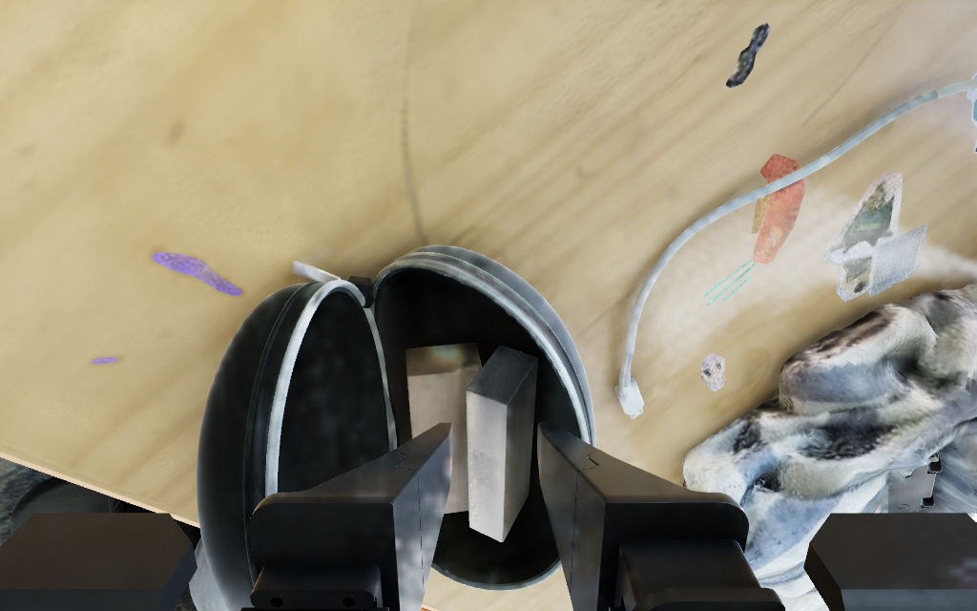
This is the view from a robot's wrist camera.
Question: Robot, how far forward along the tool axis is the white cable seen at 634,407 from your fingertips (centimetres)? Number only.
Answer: 7.0

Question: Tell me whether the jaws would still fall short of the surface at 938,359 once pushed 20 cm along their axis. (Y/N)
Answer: N.

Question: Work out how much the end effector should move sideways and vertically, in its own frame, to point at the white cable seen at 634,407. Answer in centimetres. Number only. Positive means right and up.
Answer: (6.2, -3.2)

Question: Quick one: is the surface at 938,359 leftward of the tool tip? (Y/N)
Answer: N.

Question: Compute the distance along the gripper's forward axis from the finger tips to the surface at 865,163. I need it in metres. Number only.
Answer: 0.081

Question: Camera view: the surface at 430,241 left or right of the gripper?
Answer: left

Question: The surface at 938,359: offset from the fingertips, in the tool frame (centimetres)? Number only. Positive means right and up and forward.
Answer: (21.3, -2.4, 10.0)

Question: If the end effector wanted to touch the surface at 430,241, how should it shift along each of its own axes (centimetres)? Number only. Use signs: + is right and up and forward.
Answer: (-2.0, 5.6, 2.2)

